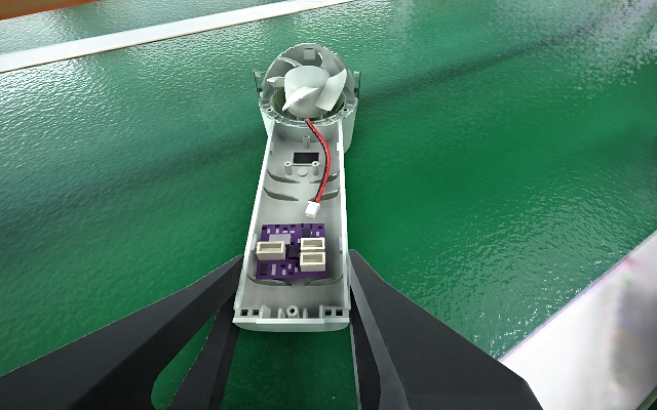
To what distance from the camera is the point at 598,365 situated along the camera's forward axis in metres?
0.119

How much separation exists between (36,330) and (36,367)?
121mm

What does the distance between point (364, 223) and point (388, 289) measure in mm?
92

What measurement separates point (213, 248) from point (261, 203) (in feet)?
0.151

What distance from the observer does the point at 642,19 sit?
1.138 ft

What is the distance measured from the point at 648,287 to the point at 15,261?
1.074ft

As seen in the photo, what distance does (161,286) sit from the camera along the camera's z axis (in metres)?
0.141

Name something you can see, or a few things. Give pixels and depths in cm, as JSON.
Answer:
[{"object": "white handheld fan", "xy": [298, 193], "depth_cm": 14.9}, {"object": "purple circuit board", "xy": [288, 250], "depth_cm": 11.9}]

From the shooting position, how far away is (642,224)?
0.165 meters

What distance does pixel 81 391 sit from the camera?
43 millimetres

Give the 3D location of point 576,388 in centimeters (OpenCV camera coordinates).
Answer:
(10.1, 7.5, 11.4)

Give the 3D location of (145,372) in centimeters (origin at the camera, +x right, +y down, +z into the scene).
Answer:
(-3.6, 3.3, 5.5)

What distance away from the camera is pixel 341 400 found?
0.113 m

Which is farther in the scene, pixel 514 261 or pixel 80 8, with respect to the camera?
pixel 80 8

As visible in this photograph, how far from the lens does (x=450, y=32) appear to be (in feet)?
1.061

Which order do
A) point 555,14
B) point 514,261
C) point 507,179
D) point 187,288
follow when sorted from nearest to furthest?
point 187,288 → point 514,261 → point 507,179 → point 555,14

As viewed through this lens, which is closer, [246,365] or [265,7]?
[246,365]

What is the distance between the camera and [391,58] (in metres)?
0.285
